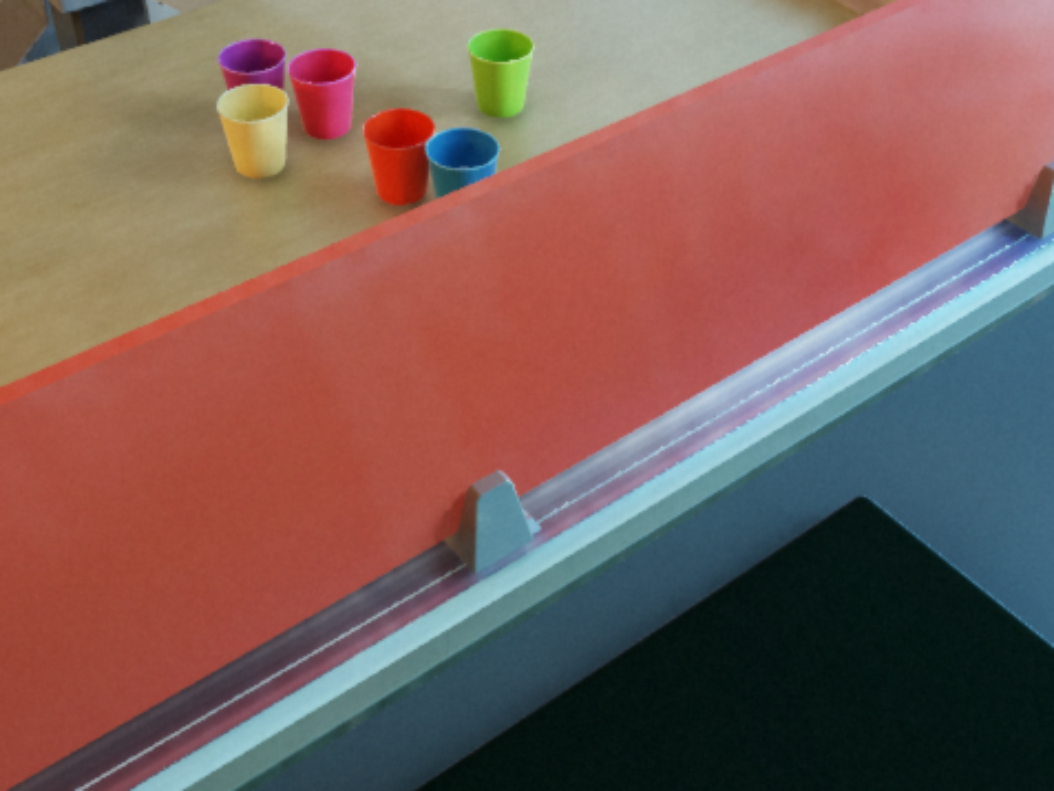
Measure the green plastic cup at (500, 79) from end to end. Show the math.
True size ≈ 10.3 cm
Endpoints: (500, 28), (500, 116)
Size in the image = 116 - 28 = 88 px
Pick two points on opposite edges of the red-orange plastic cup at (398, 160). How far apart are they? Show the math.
True size ≈ 10.3 cm
Endpoints: (398, 108), (398, 204)
Size in the image = 204 - 108 = 96 px
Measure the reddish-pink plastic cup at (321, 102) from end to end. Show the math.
True size ≈ 10.2 cm
Endpoints: (321, 49), (321, 138)
Size in the image = 138 - 49 = 89 px
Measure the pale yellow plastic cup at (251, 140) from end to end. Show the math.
True size ≈ 10.3 cm
Endpoints: (251, 84), (251, 178)
Size in the image = 178 - 84 = 94 px
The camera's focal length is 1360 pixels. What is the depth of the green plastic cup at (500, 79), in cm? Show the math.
Depth = focal length * true size / size in the image = 1360 * 10.3 / 88 = 159.2 cm
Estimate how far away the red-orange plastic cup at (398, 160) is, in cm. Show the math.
Depth = focal length * true size / size in the image = 1360 * 10.3 / 96 = 145.9 cm
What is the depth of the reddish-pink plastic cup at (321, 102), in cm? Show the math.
Depth = focal length * true size / size in the image = 1360 * 10.2 / 89 = 155.9 cm
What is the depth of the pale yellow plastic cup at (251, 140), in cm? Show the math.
Depth = focal length * true size / size in the image = 1360 * 10.3 / 94 = 149.0 cm
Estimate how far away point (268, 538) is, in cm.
87.5
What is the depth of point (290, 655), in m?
0.953
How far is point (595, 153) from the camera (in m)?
0.868
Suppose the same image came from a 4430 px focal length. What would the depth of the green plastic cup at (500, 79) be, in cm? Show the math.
Depth = focal length * true size / size in the image = 4430 * 10.3 / 88 = 518.5 cm
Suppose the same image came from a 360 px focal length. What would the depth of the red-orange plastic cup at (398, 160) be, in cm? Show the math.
Depth = focal length * true size / size in the image = 360 * 10.3 / 96 = 38.6 cm
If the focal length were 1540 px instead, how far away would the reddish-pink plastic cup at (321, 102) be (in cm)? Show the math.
Depth = focal length * true size / size in the image = 1540 * 10.2 / 89 = 176.5 cm
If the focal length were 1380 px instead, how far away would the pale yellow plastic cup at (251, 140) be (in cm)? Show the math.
Depth = focal length * true size / size in the image = 1380 * 10.3 / 94 = 151.2 cm
